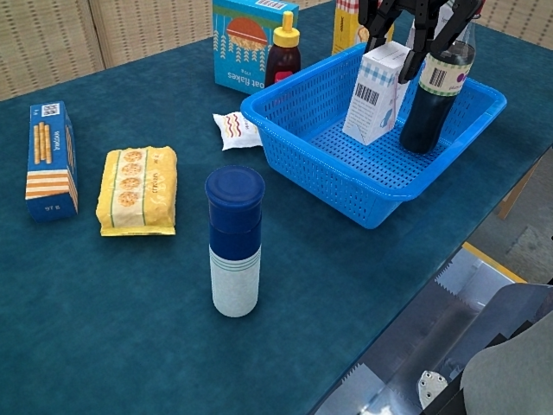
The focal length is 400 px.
Input: I want to know how far the long blue box at x=55, y=156 is from the camera.
Output: 53.6cm
Input: I want to know how far the soda bottle at x=432, y=85 is from the camera.
Output: 57.5cm
Input: I want to know how far the white milk carton at x=376, y=97 is from the camera.
Output: 46.1cm
Input: I want to know how far pixel x=129, y=162 is from the camera.
Output: 52.7cm
Input: I want to know how far pixel x=35, y=186 is from the camera.
Output: 49.4cm
Input: I want to know how far pixel x=34, y=85 is from the camera.
Output: 120.3cm
Input: At what distance from the camera does pixel x=456, y=8 appear?
Output: 39.2cm
